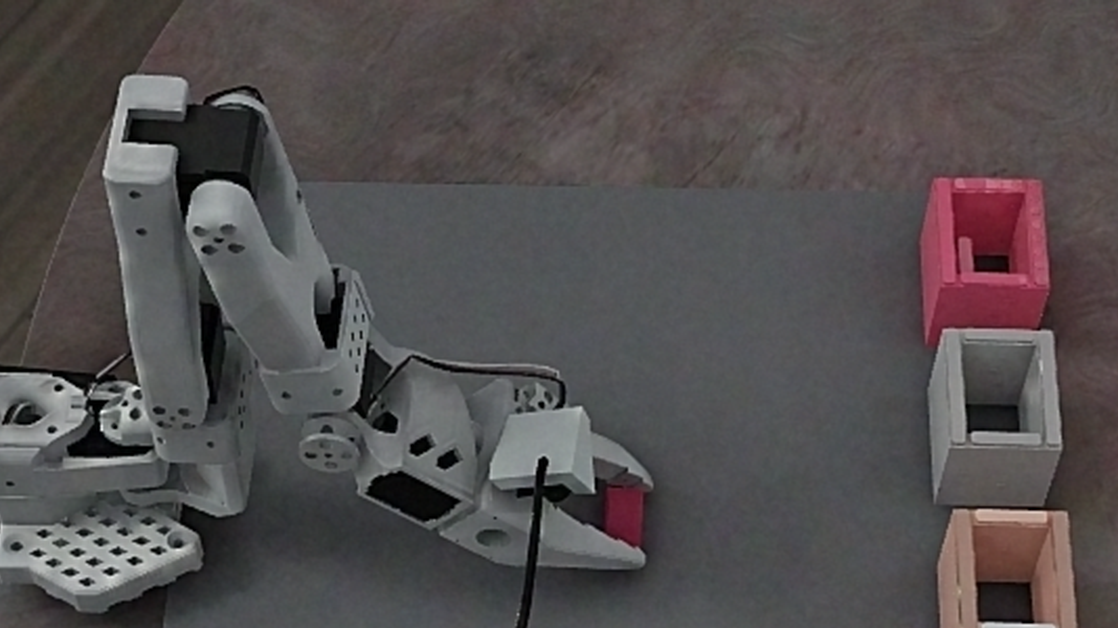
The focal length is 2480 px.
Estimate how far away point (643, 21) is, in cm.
124.7
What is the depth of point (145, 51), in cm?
222.6
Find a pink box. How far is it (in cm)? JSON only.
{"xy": [955, 298], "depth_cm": 111.0}
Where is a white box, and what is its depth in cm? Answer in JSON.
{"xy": [982, 375], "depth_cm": 110.7}
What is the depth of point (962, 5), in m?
1.250
